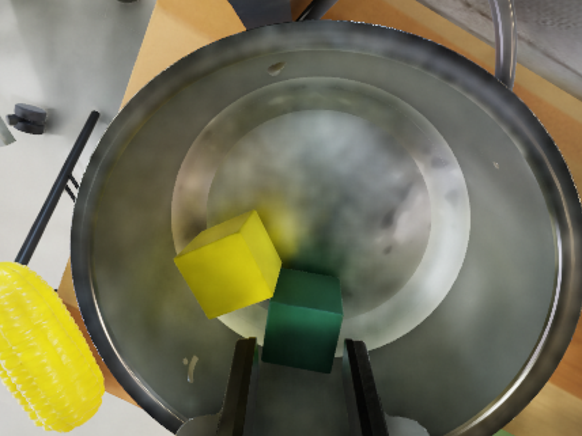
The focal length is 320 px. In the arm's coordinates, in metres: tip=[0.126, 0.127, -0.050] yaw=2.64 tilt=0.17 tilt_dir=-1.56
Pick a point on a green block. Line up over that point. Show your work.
Green block: at (299, 330)
Spot straight below the gripper: (302, 347)
Gap right in the picture ≈ -0.001 m
Gap up in the picture ≈ 0.008 m
Picture right, in the arm's axes = (cos(yaw), sin(yaw)) = (cos(2.64), sin(2.64)) = (-0.877, 0.481)
Picture up, in the arm's axes = (-sin(yaw), cos(yaw)) = (-0.481, -0.877)
Move = gap right · picture right + gap up · picture up = -0.001 · (-0.877, 0.481) + 0.008 · (-0.481, -0.877) = (-0.003, -0.007) m
New position = tip + move = (0.126, 0.127) + (-0.003, -0.007) = (0.123, 0.120) m
Length of the move = √((-0.003)² + (-0.007)²) = 0.008 m
Lined up to begin with (within 0.02 m)? 0.008 < 0.02, so yes
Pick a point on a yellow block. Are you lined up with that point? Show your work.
Yellow block: at (218, 262)
Spot straight below the gripper: (302, 347)
Gap right in the picture ≈ -0.031 m
Gap up in the picture ≈ 0.036 m
Picture right, in the arm's axes = (cos(yaw), sin(yaw)) = (cos(2.64), sin(2.64)) = (-0.877, 0.481)
Picture up, in the arm's axes = (-sin(yaw), cos(yaw)) = (-0.481, -0.877)
Move = gap right · picture right + gap up · picture up = -0.031 · (-0.877, 0.481) + 0.036 · (-0.481, -0.877) = (0.010, -0.046) m
New position = tip + move = (0.126, 0.127) + (0.010, -0.046) = (0.136, 0.081) m
Length of the move = √(0.010² + (-0.046)²) = 0.047 m
Lined up (within 0.02 m)? 0.047 ≥ 0.02, so no
